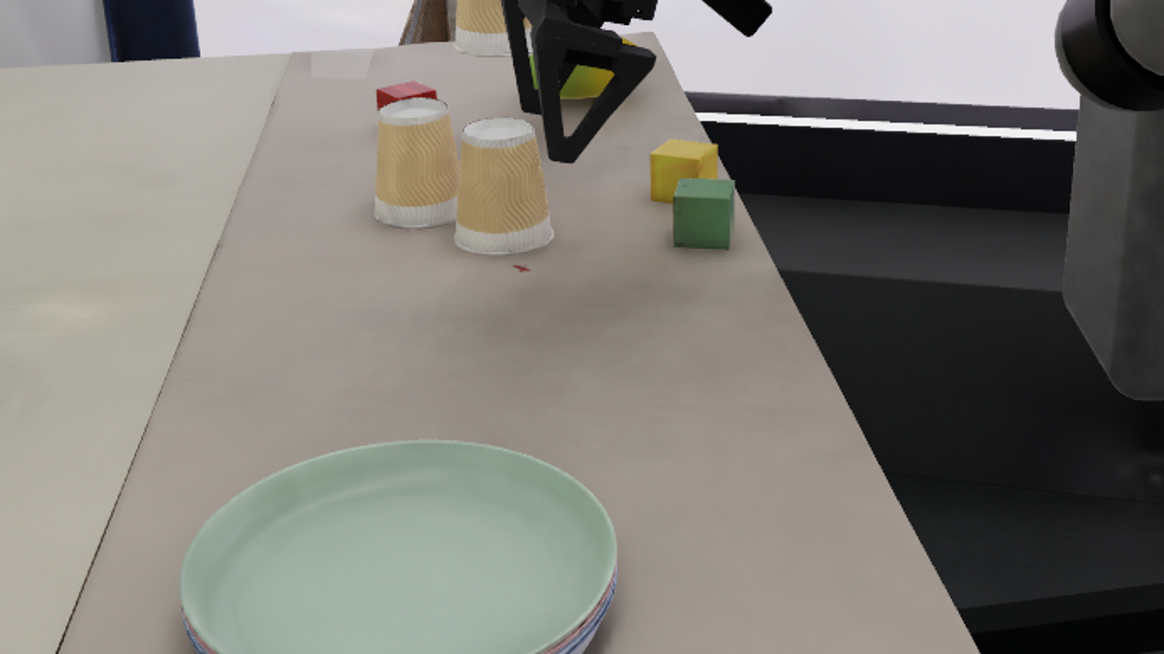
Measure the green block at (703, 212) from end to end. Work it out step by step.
Real span ≈ 5.2 cm
Opposite edges: (703, 178), (703, 248)
Apparent span = 248 - 178 = 70 px
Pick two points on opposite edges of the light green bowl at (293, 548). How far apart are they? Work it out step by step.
Real span ≈ 19.0 cm
Opposite edges: (183, 558), (615, 558)
Apparent span = 615 - 183 = 432 px
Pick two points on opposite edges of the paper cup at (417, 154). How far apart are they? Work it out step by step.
Real span ≈ 10.3 cm
Opposite edges: (414, 230), (421, 97)
Apparent span = √((421 - 414)² + (230 - 97)²) = 133 px
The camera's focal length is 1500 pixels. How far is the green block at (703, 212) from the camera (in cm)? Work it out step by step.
Distance from the camera = focal length × real span / apparent span = 1500 × 5.2 / 70 = 111.4 cm
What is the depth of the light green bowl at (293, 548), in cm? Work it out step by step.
Distance from the camera = focal length × real span / apparent span = 1500 × 19.0 / 432 = 66.0 cm
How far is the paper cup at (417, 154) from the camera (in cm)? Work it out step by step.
Distance from the camera = focal length × real span / apparent span = 1500 × 10.3 / 133 = 116.2 cm
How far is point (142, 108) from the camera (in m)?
1.43
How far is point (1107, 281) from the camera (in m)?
1.04
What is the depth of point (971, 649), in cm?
62.7
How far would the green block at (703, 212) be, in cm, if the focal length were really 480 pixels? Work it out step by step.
Distance from the camera = focal length × real span / apparent span = 480 × 5.2 / 70 = 35.7 cm
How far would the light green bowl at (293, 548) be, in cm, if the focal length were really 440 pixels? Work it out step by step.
Distance from the camera = focal length × real span / apparent span = 440 × 19.0 / 432 = 19.4 cm
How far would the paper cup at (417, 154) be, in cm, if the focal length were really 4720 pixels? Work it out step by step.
Distance from the camera = focal length × real span / apparent span = 4720 × 10.3 / 133 = 365.5 cm
